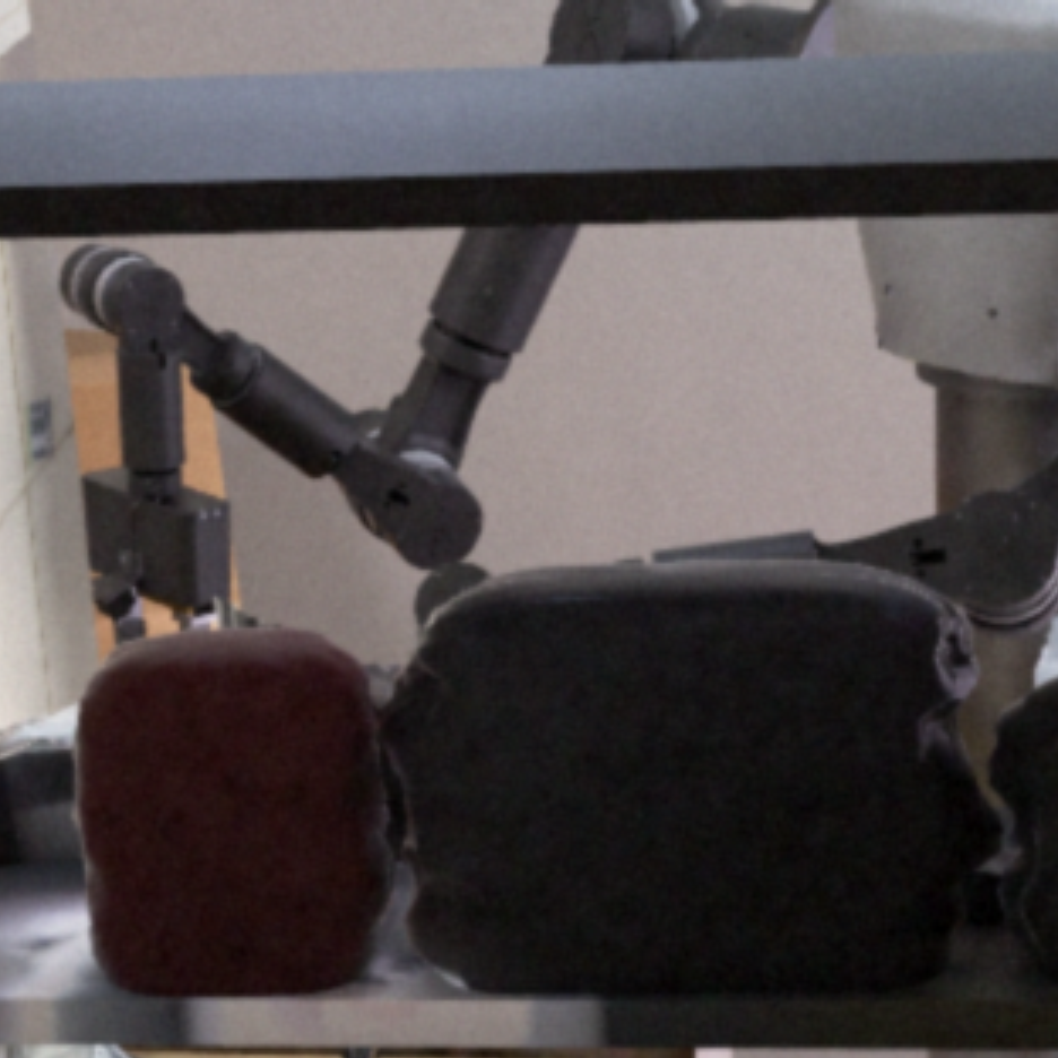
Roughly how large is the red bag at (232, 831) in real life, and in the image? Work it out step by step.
Physical size ≈ 18.2 cm
Opposite edges: (206, 630), (254, 996)
Size in the image = √((254 − 206)² + (996 − 630)²) = 369 px
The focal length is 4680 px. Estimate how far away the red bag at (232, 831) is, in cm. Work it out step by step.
Depth = focal length × physical size / size in the image = 4680 × 18.2 / 369 = 230.8 cm
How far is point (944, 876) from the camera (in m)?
2.262
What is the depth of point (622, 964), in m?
2.285
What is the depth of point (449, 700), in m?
2.261
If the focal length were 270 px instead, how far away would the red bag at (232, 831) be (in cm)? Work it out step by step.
Depth = focal length × physical size / size in the image = 270 × 18.2 / 369 = 13.3 cm
